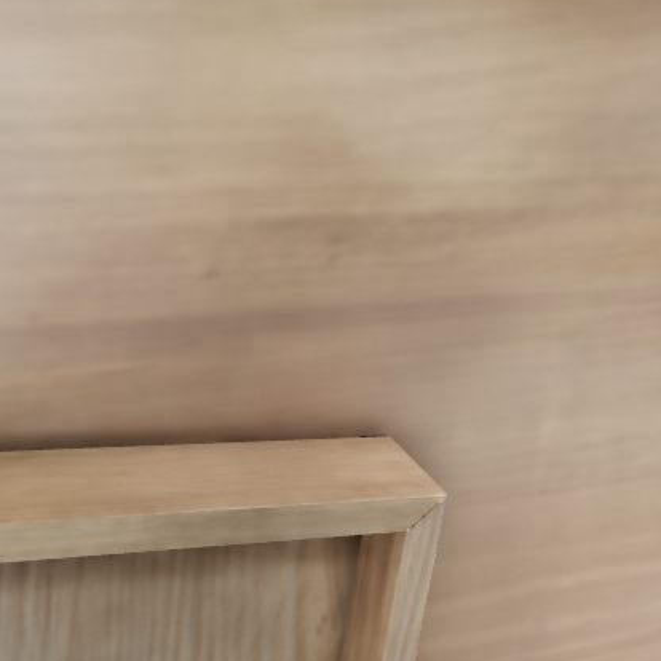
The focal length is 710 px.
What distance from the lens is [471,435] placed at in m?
0.185

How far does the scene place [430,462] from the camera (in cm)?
18.3

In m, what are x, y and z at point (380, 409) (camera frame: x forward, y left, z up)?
(0.172, -0.009, -0.017)

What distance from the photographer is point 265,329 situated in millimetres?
152

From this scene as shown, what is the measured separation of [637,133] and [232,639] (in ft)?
0.479

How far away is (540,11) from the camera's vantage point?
0.497 ft

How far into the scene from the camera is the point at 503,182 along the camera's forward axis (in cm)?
16.3

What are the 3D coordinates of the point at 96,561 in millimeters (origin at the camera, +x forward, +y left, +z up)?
(143, 49, -46)

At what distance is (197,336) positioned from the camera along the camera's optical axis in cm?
14.6

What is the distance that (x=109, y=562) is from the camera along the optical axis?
0.145m

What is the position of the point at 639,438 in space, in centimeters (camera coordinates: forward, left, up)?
(20.8, -7.7, -2.5)

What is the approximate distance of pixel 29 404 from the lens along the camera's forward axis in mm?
136

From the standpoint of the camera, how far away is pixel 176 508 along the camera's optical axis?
130 millimetres
